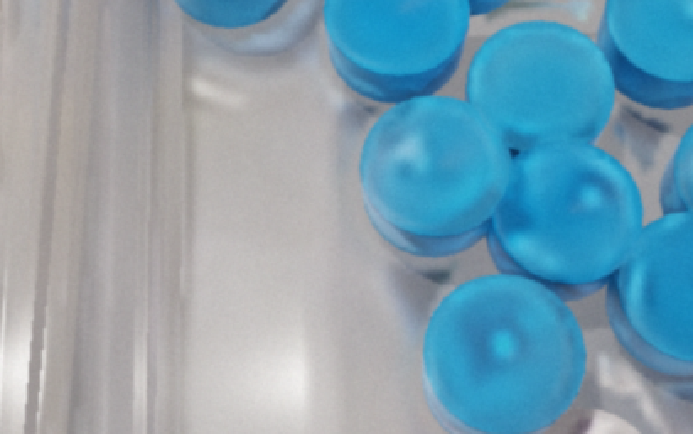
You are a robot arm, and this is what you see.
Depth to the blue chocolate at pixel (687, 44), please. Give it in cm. 15.2 cm
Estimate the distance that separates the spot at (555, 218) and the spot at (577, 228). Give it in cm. 0.3 cm
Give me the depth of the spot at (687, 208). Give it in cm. 14.5 cm
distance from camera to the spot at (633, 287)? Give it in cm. 14.2 cm
